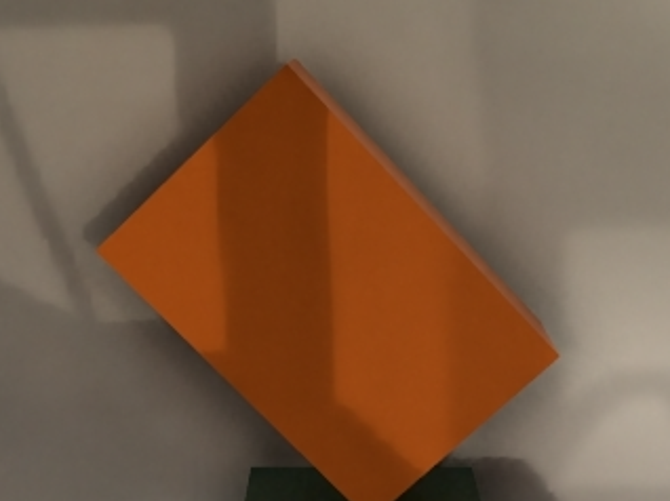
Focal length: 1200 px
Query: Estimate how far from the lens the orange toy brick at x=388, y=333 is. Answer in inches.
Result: 2.9
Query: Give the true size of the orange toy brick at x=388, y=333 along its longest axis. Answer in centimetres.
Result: 2.4
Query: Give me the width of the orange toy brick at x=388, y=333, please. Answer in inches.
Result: 0.6
